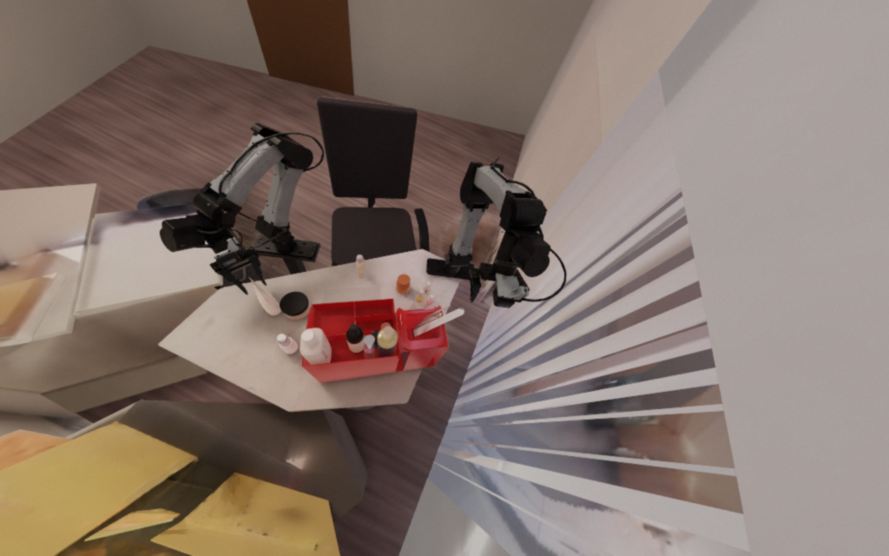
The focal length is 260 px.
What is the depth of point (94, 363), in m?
1.14
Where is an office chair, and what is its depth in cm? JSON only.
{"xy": [372, 144], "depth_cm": 124.5}
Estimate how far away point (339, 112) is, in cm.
109.6
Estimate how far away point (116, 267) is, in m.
0.97
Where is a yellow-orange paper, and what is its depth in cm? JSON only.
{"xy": [147, 520], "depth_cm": 52.6}
